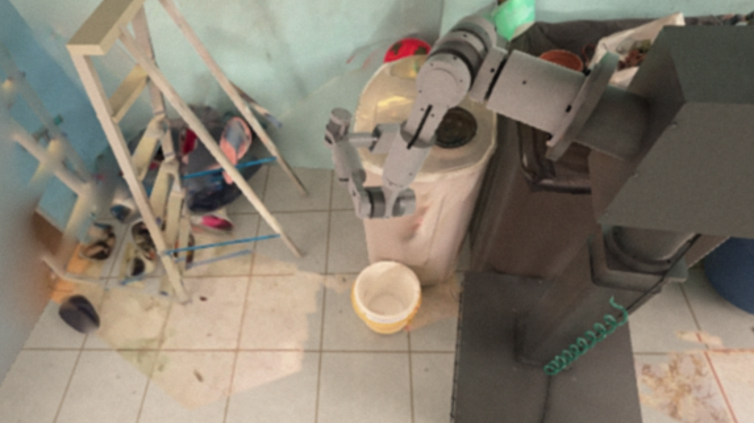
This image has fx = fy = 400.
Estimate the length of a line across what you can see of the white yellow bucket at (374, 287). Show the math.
Actual size ≈ 28.9 cm
Edges: (354, 292), (419, 292)
Size in the image = 419 - 354 = 65 px
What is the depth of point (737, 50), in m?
0.52
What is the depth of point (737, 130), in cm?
50.5
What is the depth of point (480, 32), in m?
0.66
